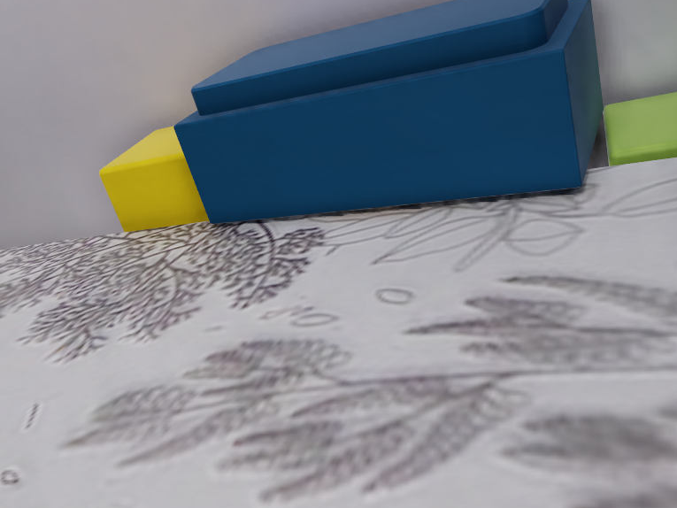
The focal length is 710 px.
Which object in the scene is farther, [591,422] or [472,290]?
[472,290]

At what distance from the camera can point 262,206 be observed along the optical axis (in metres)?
0.122

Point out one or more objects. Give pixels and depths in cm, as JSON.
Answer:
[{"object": "blue toy block", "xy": [503, 92], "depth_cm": 9.7}]

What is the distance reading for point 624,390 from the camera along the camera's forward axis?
6.3 centimetres

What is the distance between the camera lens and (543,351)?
0.071 metres

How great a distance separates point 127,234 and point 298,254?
0.156 feet

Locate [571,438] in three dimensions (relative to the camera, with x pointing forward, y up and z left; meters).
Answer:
(0.060, -0.015, -0.019)

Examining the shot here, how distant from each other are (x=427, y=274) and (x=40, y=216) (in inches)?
5.09

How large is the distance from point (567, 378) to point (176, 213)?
0.292ft

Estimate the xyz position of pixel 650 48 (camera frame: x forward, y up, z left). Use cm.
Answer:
(12.4, 3.4, -5.2)

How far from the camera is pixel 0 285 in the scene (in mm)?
132

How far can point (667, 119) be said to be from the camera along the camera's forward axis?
4.46 inches

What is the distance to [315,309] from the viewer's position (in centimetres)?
9.1

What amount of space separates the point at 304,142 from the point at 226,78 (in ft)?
0.062

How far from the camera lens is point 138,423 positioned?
7.8cm

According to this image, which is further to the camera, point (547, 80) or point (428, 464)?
point (547, 80)

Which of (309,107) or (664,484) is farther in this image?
(309,107)

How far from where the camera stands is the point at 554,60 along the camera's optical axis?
92 millimetres
